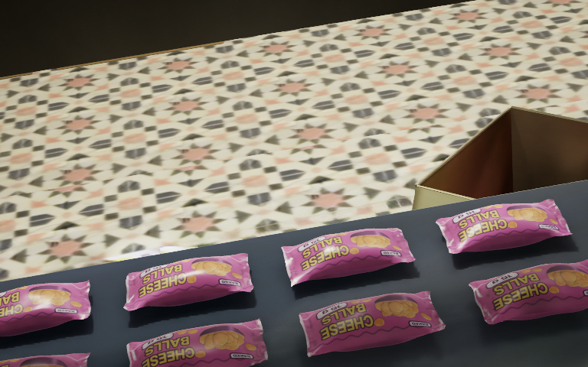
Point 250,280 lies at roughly 1.21 metres from the camera.
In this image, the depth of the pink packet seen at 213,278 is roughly 1.19 metres.
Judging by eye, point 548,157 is 1.99 metres from the camera.
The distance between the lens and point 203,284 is 1.19 metres.
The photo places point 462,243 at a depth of 1.22 metres.
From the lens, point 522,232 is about 1.21 metres away.
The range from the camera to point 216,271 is 1.20 metres.
